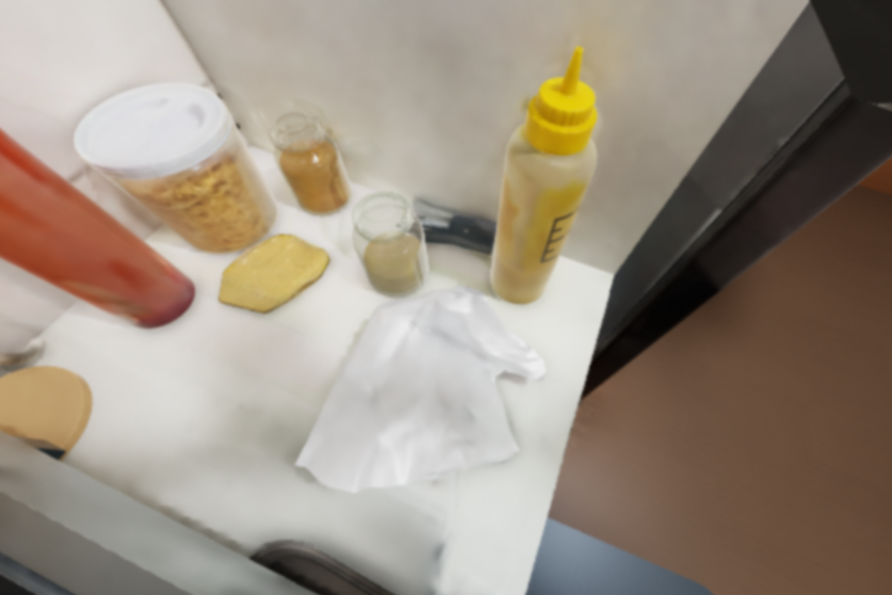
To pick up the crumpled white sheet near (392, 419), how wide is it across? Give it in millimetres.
199

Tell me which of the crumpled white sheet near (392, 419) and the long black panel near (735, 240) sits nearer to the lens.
crumpled white sheet

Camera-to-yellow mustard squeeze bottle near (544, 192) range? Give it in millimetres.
302

